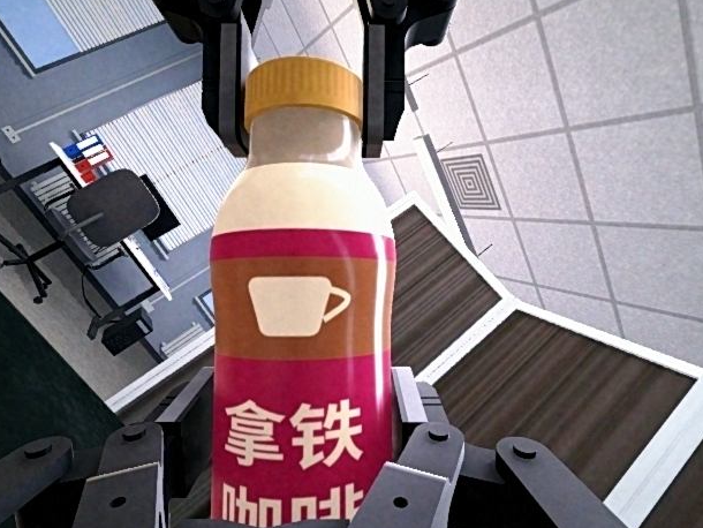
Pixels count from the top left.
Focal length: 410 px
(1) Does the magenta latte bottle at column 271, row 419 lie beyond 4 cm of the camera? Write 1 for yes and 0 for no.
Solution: 1
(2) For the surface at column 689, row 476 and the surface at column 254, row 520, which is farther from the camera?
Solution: The surface at column 689, row 476.
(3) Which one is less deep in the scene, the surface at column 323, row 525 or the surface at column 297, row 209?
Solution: The surface at column 323, row 525.
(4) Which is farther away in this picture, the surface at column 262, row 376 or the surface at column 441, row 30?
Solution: The surface at column 441, row 30.
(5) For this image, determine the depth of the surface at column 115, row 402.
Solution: 106.9 cm.
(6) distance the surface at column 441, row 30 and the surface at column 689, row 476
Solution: 97.6 cm.
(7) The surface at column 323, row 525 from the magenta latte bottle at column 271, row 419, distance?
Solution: 3.4 cm.
